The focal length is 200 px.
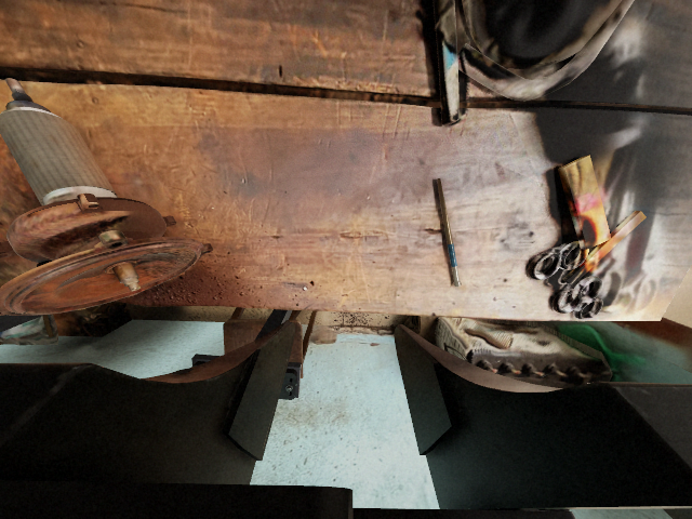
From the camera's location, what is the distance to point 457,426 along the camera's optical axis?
0.069 m

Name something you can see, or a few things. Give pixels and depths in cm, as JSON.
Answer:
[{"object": "flat yellow block", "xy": [586, 229], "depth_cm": 32.5}, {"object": "rusty pump", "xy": [62, 236], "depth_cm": 21.6}]

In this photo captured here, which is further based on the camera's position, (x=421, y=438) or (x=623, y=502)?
(x=421, y=438)

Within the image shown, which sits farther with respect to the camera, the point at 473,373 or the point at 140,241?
the point at 140,241

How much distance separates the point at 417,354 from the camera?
0.318 ft

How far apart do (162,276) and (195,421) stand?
376 mm

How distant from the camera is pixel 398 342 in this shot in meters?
0.132

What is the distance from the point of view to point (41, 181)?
9.15 inches

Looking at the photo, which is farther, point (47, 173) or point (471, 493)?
point (47, 173)

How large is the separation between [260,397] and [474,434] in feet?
0.264

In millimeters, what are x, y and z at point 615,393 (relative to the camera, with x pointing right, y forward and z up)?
(39, 29, -19)

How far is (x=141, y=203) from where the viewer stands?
26.3 centimetres

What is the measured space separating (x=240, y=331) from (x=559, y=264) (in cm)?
93.0

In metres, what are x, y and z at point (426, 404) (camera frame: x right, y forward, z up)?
(0.035, 0.088, -0.063)

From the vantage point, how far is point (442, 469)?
80 millimetres

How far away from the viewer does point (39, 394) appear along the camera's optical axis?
2.7 centimetres

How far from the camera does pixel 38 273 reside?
0.178 m

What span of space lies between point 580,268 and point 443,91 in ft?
1.246
